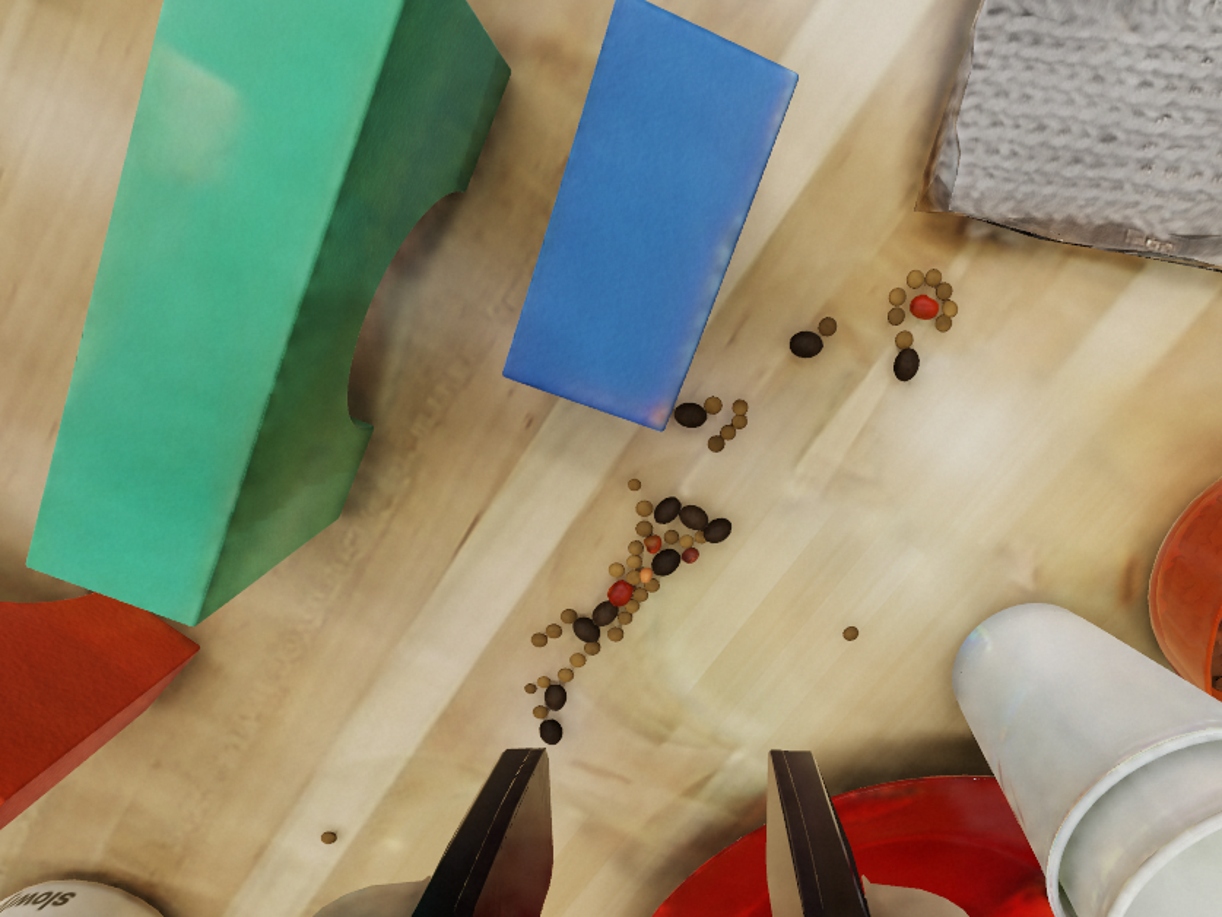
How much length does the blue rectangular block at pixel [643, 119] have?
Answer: 7.4 cm
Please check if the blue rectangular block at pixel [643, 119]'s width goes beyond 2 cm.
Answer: Yes
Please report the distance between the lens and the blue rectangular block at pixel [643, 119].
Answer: 12.5 cm
